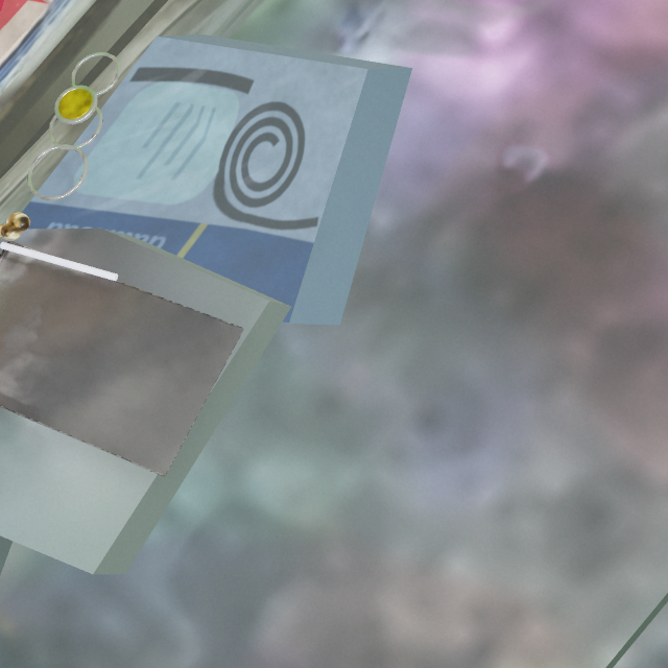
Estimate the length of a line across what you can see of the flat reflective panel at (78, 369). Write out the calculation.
Actual span ≈ 7.4 cm
Edge pixels: (53, 430), (116, 280)
Span in pixels = √((116 − 53)² + (430 − 280)²) = 163 px
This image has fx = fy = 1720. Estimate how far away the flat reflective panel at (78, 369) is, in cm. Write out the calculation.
Depth = focal length × actual span ÷ span in pixels = 1720 × 7.4 ÷ 163 = 78.1 cm
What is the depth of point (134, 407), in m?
0.746
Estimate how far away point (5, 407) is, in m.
0.762
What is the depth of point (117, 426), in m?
0.745
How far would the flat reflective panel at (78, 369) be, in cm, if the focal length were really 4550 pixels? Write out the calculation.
Depth = focal length × actual span ÷ span in pixels = 4550 × 7.4 ÷ 163 = 206.6 cm
